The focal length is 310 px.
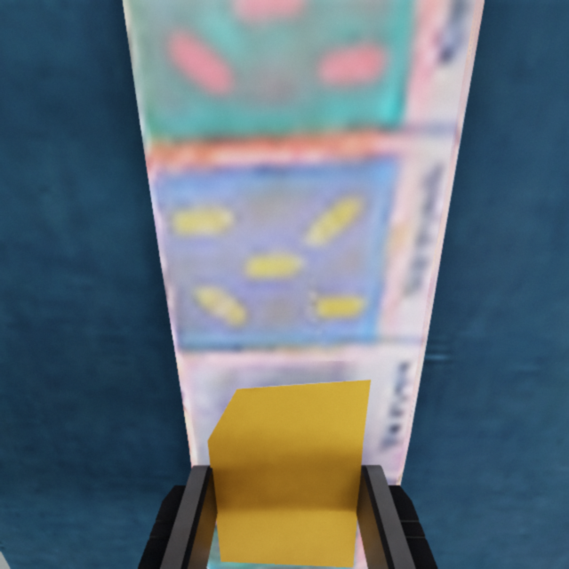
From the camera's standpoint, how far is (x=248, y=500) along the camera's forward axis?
105 millimetres

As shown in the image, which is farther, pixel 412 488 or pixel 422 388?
pixel 412 488

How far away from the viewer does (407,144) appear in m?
0.074

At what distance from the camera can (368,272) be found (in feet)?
0.278

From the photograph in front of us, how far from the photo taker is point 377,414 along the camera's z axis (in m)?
0.102

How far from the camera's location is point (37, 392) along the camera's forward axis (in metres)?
0.140

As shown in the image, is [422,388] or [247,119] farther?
[422,388]

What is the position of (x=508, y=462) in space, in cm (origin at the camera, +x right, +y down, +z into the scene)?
(11.2, 8.9, 15.4)

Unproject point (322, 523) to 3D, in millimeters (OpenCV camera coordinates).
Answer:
(13, 84, 109)

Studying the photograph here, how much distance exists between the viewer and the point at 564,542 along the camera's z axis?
0.579ft

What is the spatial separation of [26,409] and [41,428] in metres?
0.012

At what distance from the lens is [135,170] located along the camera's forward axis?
10.6cm

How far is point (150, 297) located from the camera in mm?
123

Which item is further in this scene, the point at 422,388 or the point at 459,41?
the point at 422,388

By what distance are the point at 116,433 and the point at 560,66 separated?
0.222m

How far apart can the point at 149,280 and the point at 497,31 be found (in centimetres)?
14.0

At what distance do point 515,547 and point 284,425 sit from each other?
0.629 feet
